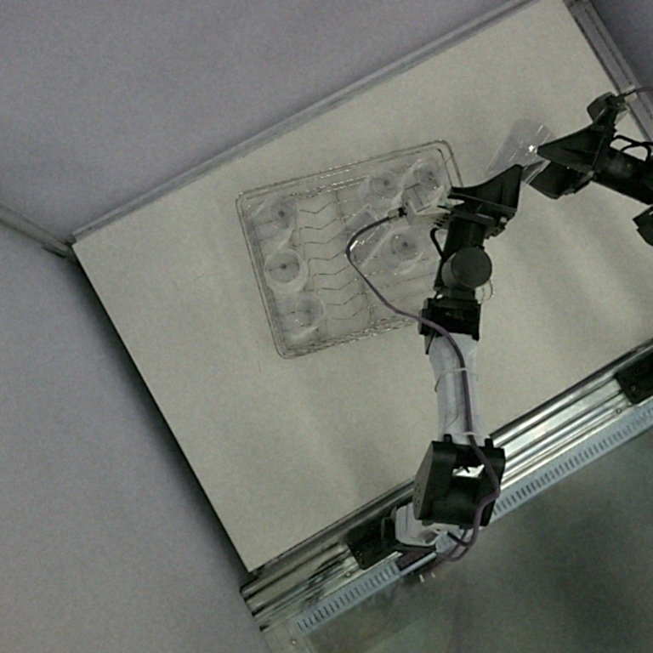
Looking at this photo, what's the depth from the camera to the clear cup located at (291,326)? 105 cm from the camera.
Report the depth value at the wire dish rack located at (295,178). Around 107 cm.
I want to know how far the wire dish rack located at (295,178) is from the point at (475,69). Best guess: 46 cm.
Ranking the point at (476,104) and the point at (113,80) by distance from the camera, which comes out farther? Probably the point at (476,104).
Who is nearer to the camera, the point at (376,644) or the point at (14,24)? The point at (14,24) is nearer.
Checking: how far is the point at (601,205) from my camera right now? Roughly 121 cm.
